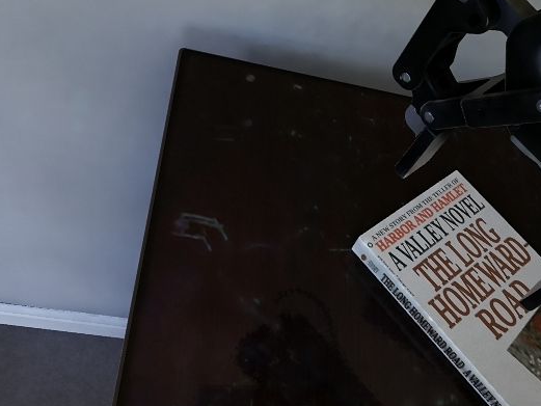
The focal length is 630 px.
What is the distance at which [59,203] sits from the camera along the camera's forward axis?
78.0 centimetres

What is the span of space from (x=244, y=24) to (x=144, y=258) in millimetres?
225

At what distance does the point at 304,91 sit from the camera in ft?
1.654

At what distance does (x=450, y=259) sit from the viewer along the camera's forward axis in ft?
1.413

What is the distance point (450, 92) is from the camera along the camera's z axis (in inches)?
10.76

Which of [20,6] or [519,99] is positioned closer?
[519,99]

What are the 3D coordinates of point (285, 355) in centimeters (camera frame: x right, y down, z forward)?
(0.9, 9.4, 38.9)

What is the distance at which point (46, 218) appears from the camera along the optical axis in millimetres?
814

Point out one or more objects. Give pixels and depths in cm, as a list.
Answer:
- white paperback book [458, 252]: 43.5 cm

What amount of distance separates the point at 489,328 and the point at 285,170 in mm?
176

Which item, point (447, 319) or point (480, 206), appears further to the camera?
point (480, 206)

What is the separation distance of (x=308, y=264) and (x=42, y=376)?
82.2 cm

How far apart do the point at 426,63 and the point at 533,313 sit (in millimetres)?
237

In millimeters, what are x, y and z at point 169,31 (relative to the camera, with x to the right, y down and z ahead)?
(-84, -143, 535)

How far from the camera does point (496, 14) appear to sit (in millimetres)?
230

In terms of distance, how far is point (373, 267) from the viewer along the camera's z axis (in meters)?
0.427

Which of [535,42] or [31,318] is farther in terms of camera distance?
[31,318]

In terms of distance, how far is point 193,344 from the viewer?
38.0 cm
